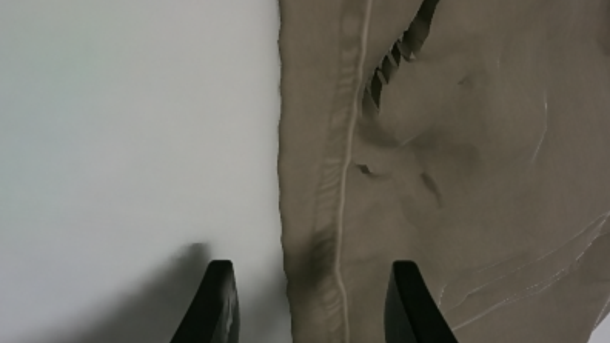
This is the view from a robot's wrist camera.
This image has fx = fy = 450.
**Which one's nearer, the spot at pixel column 493, row 73 or the spot at pixel column 196, row 6?**
the spot at pixel column 196, row 6

**Which one's nearer, the spot at pixel column 418, row 157 or the spot at pixel column 596, row 113?**
the spot at pixel column 418, row 157

**Which one's nearer, the spot at pixel column 509, row 136 or the spot at pixel column 596, row 256?**
the spot at pixel column 509, row 136

**Camera distance of the spot at pixel column 341, row 328, in millimeters?**
approx. 167 millimetres

**Based on this photo, what's the distance between the spot at pixel column 596, row 113 and the spot at pixel column 596, row 256, in millimeters?**
approx. 121 millimetres

**How distant is the spot at pixel column 418, row 157 from the spot at pixel column 493, row 73, in millimeters?**
approx. 37 millimetres

